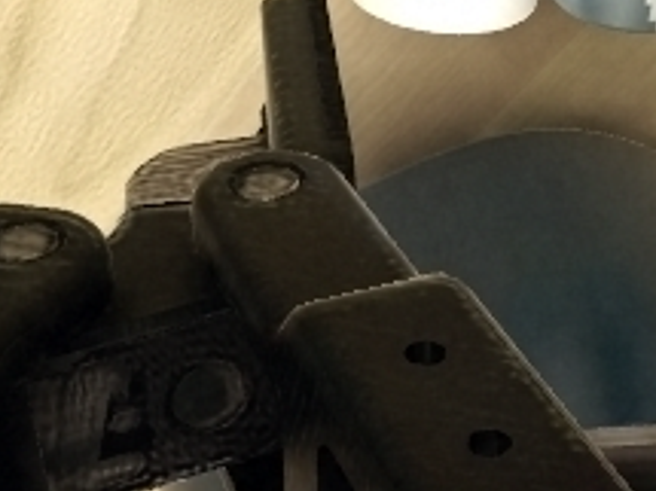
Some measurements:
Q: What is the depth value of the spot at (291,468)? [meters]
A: Roughly 0.110 meters.
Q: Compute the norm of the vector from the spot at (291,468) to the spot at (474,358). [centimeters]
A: Roughly 1.9 centimeters.
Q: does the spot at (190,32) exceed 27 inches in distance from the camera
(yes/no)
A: No.
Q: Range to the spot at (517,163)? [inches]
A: Roughly 12.0 inches.
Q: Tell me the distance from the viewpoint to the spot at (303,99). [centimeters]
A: Roughly 14.3 centimeters.
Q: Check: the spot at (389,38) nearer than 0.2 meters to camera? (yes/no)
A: No.
